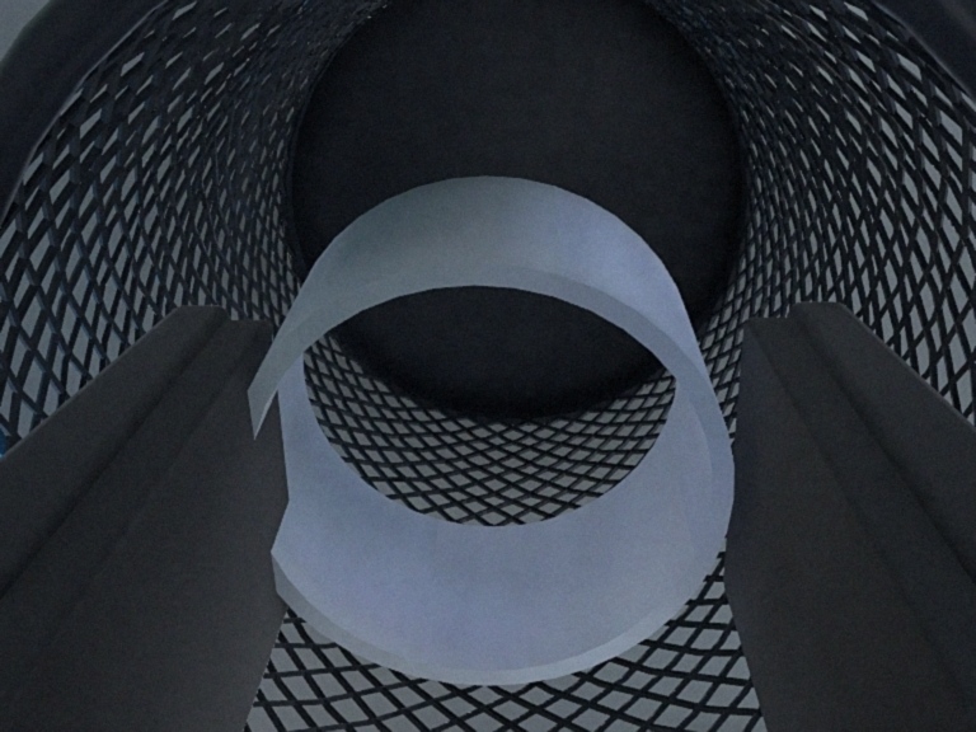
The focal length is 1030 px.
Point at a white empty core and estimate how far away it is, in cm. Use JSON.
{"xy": [492, 583], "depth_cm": 8.6}
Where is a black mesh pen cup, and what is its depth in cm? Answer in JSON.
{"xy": [630, 123], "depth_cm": 16.0}
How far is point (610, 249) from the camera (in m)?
0.071
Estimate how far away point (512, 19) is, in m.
0.155
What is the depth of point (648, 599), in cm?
7.6
